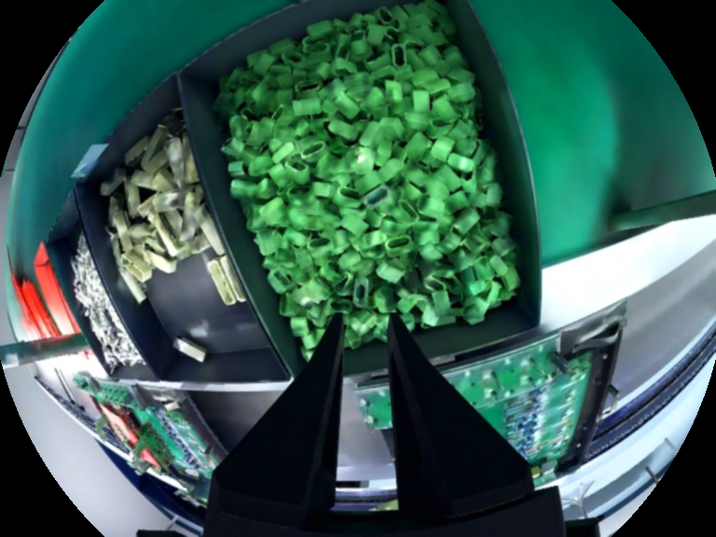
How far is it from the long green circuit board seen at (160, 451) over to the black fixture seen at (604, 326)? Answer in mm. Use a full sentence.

A string stretched from the long green circuit board seen at (160, 451) to the black fixture seen at (604, 326) would measure 705 millimeters.

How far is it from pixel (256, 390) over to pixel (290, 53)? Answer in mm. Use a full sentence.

A string stretched from pixel (256, 390) to pixel (290, 53) would measure 271 millimeters.

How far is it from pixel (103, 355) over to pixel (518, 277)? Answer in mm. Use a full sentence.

A string stretched from pixel (103, 355) to pixel (518, 277) would measure 483 millimeters.

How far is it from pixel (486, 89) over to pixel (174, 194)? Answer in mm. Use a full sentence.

A string stretched from pixel (486, 89) to pixel (174, 194) would measure 201 millimeters.

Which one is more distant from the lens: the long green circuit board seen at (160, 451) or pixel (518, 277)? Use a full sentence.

Ranking the long green circuit board seen at (160, 451) and pixel (518, 277) by depth, the farther comes out as the long green circuit board seen at (160, 451).

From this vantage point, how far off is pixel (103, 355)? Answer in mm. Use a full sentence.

The estimated depth of pixel (103, 355) from the camera is 215 millimeters.

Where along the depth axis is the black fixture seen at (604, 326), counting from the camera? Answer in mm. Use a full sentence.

Seen from the camera, the black fixture seen at (604, 326) lies at a depth of 155 millimeters.

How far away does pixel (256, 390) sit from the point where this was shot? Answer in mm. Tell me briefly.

The camera is separated from pixel (256, 390) by 214 millimeters.

